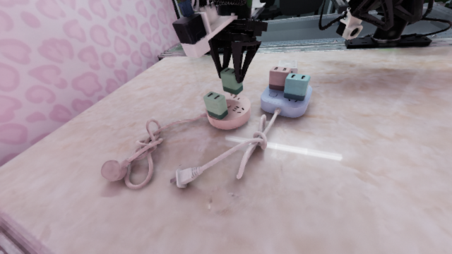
Find the distance between the teal plug at (293, 86) and the camera. (in inches) Round it. roughly 12 inches
